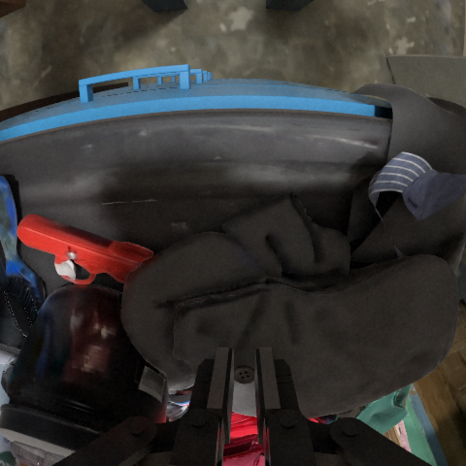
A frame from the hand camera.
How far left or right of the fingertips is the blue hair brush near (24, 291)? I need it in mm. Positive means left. 170
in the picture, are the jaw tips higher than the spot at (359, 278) no
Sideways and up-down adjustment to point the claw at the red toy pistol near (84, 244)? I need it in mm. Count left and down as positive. [98, -41]
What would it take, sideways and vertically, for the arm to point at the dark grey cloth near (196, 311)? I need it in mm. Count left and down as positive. [26, -10]
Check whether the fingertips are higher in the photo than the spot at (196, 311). no
